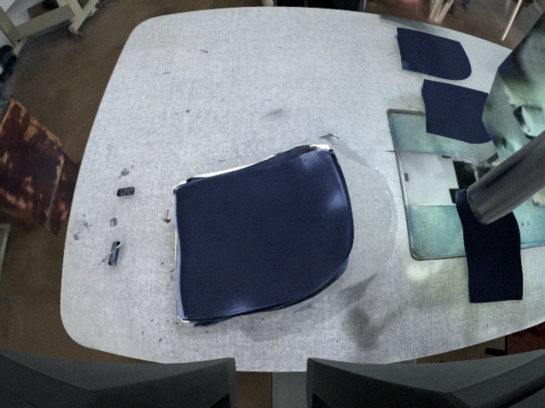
[request] Give me the depth of the sewing machine plate at x=431, y=179. (Unit: centimeters)
[reply] 29.1
[request] what is distance of pixel x=412, y=42 to the camera
(Unit: centimeters)
[reply] 36.8
[request] If I'm looking through this camera, how far away is pixel x=202, y=260? (Unit: centimeters)
[reply] 20.1
[request] At what distance from the camera does pixel x=291, y=252 appear? (Unit: centimeters)
[reply] 20.3
[request] Can you tell if pixel x=318, y=199 is more than 10 cm away from the camera? (yes/no)
[reply] yes
[request] How far back from the lens is pixel x=510, y=297? (Unit: centimeters)
[reply] 24.5
